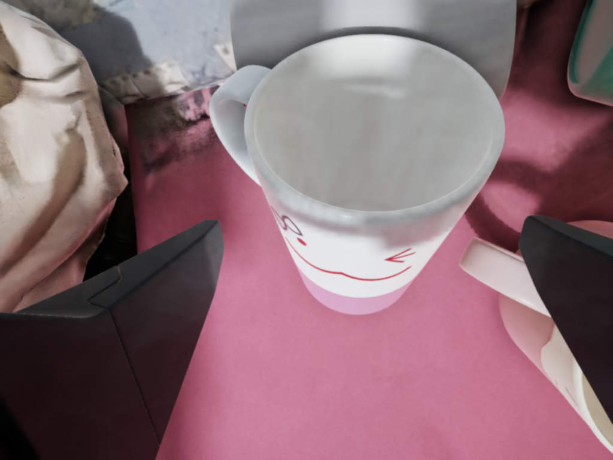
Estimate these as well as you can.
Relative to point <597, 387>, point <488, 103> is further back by 3.8 cm.
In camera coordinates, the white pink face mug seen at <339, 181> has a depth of 20.1 cm.
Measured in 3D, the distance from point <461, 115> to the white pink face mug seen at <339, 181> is 7.5 cm.
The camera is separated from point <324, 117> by 16.6 cm.
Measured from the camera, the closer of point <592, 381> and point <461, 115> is point <592, 381>.
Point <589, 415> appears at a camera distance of 13.3 cm.
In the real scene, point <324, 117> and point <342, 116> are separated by 0.8 cm, point to point.
